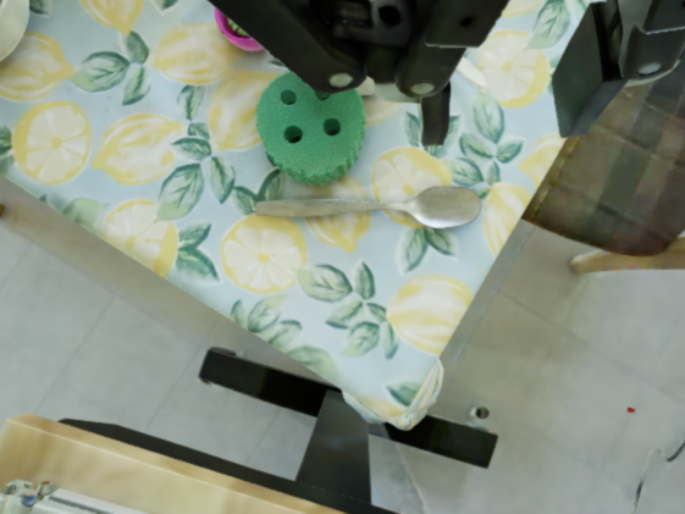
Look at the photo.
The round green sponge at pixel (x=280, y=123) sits 32.3 centimeters from the gripper's fingertips.
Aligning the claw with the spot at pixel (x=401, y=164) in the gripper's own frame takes 3.0 centimeters to the left and 10.8 centimeters up.
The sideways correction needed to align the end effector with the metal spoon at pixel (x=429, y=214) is 0.5 centimeters to the left.
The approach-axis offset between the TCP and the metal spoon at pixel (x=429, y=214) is 32.0 centimeters.
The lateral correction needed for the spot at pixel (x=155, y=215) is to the left.
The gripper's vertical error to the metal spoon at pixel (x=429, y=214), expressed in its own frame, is 6.0 centimeters up.
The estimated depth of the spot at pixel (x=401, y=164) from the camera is 49.8 centimeters.
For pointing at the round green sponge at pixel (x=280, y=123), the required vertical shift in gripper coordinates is up.
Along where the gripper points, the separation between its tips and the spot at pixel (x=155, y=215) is 30.3 centimeters.
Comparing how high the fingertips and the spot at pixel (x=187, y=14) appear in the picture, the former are lower.
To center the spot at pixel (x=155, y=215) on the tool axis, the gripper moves 25.6 centimeters to the left and 5.8 centimeters up.
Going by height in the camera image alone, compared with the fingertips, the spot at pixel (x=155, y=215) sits lower.
